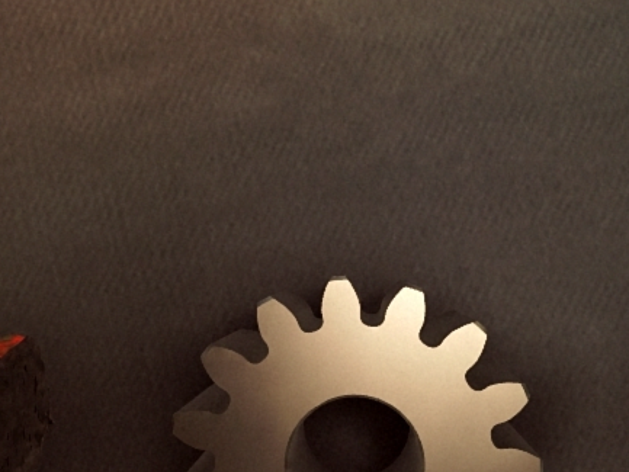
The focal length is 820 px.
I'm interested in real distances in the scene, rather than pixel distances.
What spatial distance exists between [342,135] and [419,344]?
0.127ft

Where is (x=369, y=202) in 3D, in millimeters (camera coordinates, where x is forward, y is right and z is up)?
(118, 8, 5)

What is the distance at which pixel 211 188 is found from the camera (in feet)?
0.39

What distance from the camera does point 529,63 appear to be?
0.386 feet

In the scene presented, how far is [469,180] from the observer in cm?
11.8

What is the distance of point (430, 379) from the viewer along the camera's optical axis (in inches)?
3.62

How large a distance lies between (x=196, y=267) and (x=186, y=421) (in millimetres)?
31

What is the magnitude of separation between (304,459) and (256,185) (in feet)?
0.13

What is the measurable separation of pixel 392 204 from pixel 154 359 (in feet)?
0.13

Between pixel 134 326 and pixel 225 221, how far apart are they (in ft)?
0.07

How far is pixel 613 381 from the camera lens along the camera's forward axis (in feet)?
0.38

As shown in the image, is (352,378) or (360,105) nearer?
(352,378)

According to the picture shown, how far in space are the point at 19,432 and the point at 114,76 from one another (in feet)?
0.20

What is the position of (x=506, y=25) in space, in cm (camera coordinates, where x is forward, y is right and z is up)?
(11.8, 2.8, 3.1)

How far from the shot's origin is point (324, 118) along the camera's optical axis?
11.9cm

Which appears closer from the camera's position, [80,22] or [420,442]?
[420,442]

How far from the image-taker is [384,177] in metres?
0.12

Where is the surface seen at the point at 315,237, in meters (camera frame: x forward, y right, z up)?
(0.119, 0.000, 0.000)

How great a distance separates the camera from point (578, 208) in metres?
0.12

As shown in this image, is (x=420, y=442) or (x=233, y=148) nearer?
(x=420, y=442)

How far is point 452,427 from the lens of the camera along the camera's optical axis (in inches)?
3.60
